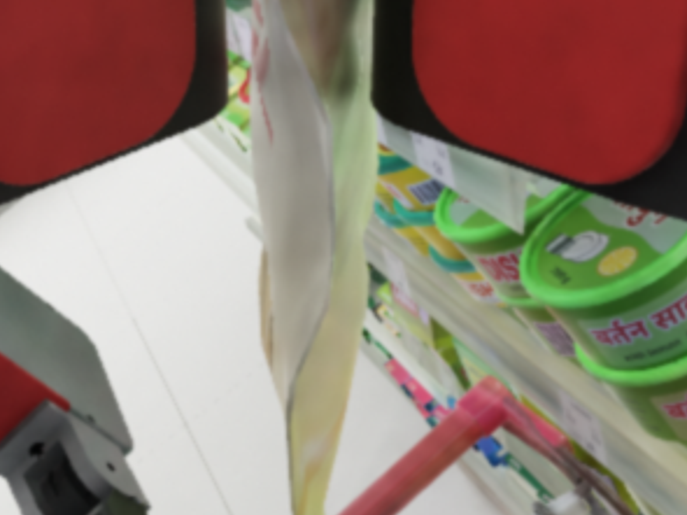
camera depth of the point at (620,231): 0.711 metres
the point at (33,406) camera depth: 0.554 metres
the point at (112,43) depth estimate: 0.122 metres
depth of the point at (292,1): 0.117 metres
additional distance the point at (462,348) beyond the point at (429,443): 0.463 metres
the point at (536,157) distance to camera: 0.124 metres
